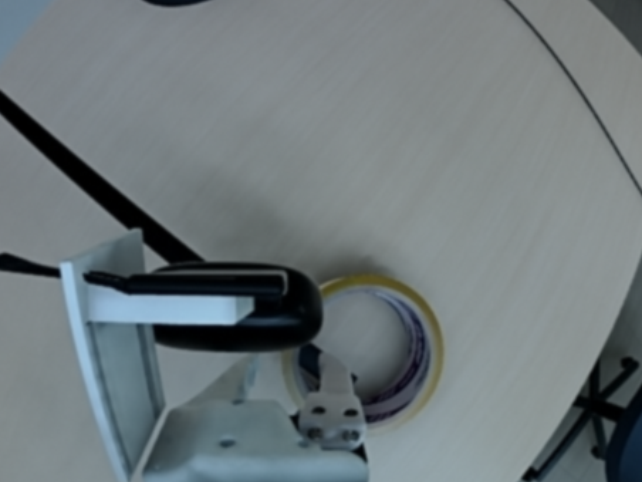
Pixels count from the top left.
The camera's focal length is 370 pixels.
To center the gripper on the large yellow tape roll @ (x=429, y=357), go left or right?
right

The spot at pixel (x=154, y=243) closer than 0.25 m to the fingertips?
Yes

How far is the spot at pixel (x=185, y=138) from the end of the gripper fingers (meters)? Just the number.
0.171

